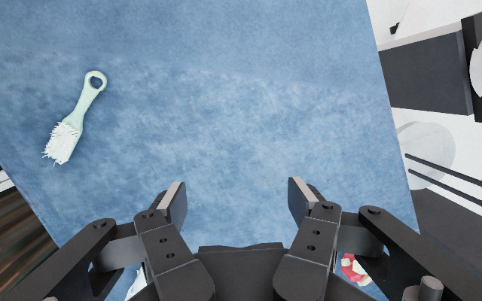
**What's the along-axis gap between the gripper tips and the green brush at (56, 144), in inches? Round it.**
9 inches ahead.

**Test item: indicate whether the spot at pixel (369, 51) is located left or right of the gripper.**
My answer: right.

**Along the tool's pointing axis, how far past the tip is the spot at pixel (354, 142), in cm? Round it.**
Close to 25 centimeters.

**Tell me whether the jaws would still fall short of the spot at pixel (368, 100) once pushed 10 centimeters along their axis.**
yes

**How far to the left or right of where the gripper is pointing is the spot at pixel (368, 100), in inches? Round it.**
That's 9 inches right.

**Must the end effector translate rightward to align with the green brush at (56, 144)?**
no

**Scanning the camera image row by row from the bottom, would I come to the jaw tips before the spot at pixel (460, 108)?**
Yes.

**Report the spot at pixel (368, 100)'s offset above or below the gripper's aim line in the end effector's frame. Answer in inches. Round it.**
Go 2 inches up.

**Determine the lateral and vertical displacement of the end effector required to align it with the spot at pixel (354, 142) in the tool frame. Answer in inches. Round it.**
The gripper should go 8 inches right and 1 inch down.

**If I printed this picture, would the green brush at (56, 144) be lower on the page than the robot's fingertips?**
No.

